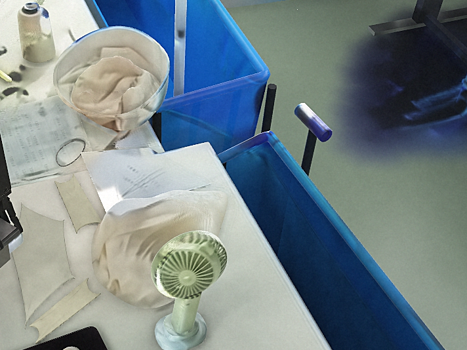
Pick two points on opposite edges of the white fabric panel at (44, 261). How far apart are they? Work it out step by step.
Actual size ≈ 6.6 cm
Edge pixels: (15, 267), (67, 258)
Apparent size = √((67 - 15)² + (267 - 258)²) = 53 px
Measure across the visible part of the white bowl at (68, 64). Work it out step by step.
Actual size ≈ 19.3 cm
Edge pixels: (55, 64), (168, 78)
Apparent size = √((168 - 55)² + (78 - 64)²) = 114 px
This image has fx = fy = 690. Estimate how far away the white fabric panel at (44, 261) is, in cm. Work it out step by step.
Distance = focal length · actual size / apparent size = 690 · 6.6 / 53 = 85.9 cm
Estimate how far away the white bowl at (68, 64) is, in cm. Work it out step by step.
Distance = focal length · actual size / apparent size = 690 · 19.3 / 114 = 116.8 cm
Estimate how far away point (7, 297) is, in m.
0.871
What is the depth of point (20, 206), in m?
0.976
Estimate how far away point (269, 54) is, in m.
2.617
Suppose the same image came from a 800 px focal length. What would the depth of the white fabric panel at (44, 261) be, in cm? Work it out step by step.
Distance = focal length · actual size / apparent size = 800 · 6.6 / 53 = 99.6 cm
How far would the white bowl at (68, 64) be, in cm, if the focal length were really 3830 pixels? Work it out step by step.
Distance = focal length · actual size / apparent size = 3830 · 19.3 / 114 = 648.4 cm
